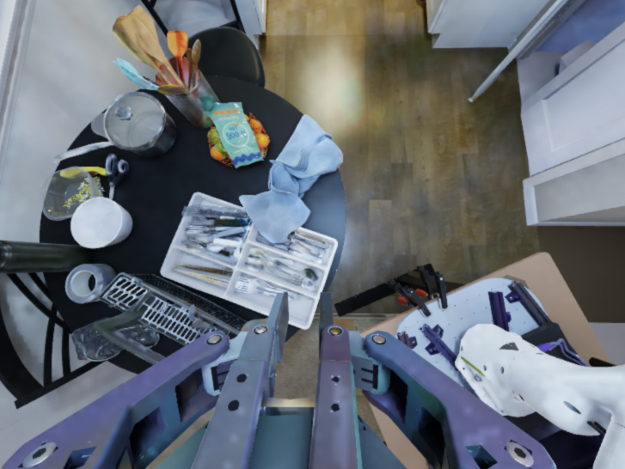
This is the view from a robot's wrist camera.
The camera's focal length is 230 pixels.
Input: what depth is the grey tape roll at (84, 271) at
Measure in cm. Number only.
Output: 73.1
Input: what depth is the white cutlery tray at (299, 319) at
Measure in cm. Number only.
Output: 71.6
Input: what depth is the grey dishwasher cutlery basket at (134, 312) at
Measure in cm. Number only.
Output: 60.8
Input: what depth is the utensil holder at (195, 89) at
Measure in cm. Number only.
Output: 67.4
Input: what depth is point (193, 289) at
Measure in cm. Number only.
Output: 75.8
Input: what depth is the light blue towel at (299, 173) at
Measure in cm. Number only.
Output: 73.8
